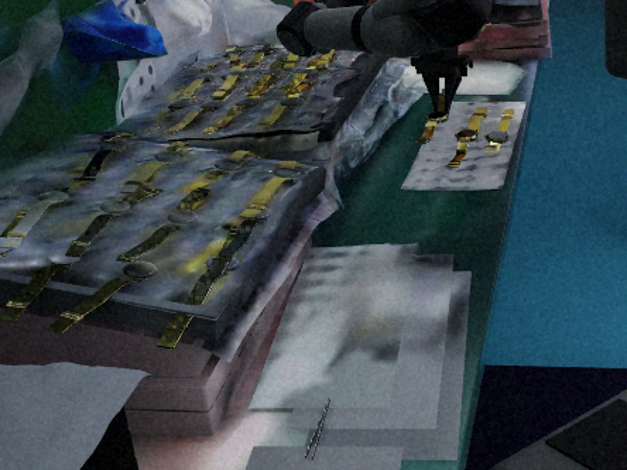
The depth of the spot at pixel <180, 14> is 1.93 m.
The camera sees the spot at pixel <438, 35> at a depth of 1.36 m.
Measured from the camera, the farther of the spot at pixel <500, 448> and the blue cloth at pixel <113, 34> is the spot at pixel <500, 448>.
Taking depth into account, the spot at pixel <500, 448> and the blue cloth at pixel <113, 34> are 1.21 m apart.
The spot at pixel <212, 174> appears at a camera distance of 1.51 m.
Between the spot at pixel <85, 117> and the spot at pixel <261, 328>, the more distant from the lens is the spot at pixel <85, 117>.
